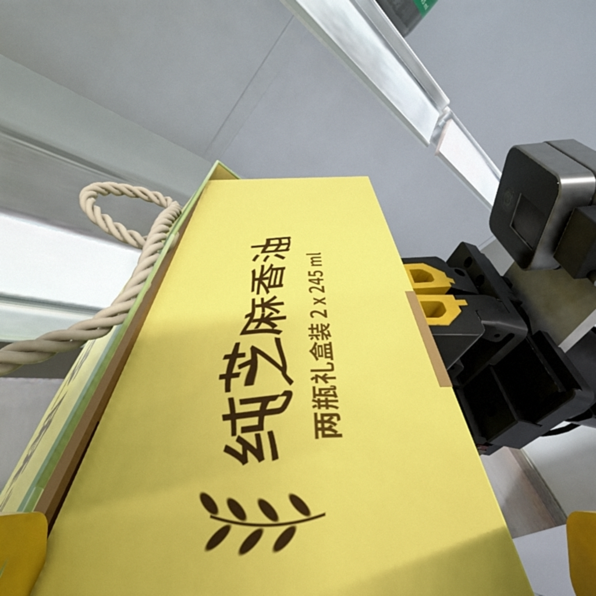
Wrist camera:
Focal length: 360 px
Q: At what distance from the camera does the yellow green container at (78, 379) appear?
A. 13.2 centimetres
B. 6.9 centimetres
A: A. 13.2 centimetres
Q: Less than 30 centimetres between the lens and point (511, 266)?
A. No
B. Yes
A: B. Yes
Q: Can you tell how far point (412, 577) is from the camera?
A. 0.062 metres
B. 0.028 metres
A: A. 0.062 metres
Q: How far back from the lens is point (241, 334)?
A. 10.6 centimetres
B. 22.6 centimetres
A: A. 10.6 centimetres
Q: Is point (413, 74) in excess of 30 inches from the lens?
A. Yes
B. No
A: B. No
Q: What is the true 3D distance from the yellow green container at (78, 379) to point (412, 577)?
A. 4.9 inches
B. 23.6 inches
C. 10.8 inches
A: A. 4.9 inches
